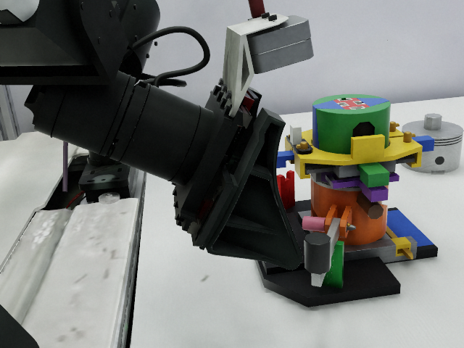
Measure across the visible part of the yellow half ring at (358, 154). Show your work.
Physical size ≈ 12.4 cm
Edge pixels: (294, 161), (421, 148)
Apparent size = √((421 − 294)² + (161 − 148)²) = 128 px
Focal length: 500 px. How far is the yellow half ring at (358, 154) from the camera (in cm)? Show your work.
Distance = focal length × physical size ÷ apparent size = 500 × 12.4 ÷ 128 = 48.4 cm
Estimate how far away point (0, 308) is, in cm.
20.8
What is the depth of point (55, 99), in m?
0.301
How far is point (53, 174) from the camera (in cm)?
81.4
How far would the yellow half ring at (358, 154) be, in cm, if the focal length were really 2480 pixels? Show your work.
Distance = focal length × physical size ÷ apparent size = 2480 × 12.4 ÷ 128 = 240.2 cm
